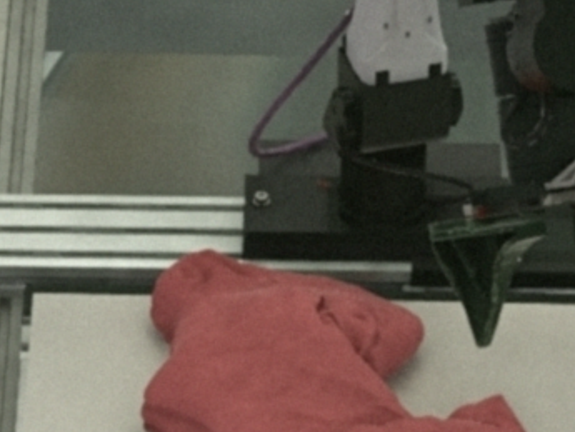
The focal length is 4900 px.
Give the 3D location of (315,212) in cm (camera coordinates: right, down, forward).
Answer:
(2.1, -0.2, 356.8)

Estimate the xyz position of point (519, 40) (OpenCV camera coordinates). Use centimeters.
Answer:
(14.6, -11.0, 308.1)

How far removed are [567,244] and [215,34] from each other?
41.0 cm

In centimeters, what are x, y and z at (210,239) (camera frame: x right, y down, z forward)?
(-5.6, 1.7, 358.5)

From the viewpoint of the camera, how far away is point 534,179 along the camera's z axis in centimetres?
312.9

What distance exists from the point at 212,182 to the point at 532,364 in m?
0.347

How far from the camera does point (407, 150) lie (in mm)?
3530

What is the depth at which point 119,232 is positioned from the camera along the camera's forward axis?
359.5cm

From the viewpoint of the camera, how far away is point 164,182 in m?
3.691

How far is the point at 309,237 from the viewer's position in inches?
139.84

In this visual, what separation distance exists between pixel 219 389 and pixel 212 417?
0.92 inches

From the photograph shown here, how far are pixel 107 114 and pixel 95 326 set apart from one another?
0.312m

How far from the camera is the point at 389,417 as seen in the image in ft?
10.907

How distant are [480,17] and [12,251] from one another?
0.505m

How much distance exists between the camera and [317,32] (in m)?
3.860

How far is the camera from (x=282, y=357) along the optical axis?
336.1 cm

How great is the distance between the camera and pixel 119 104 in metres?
3.774

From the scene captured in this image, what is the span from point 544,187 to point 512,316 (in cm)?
41.6
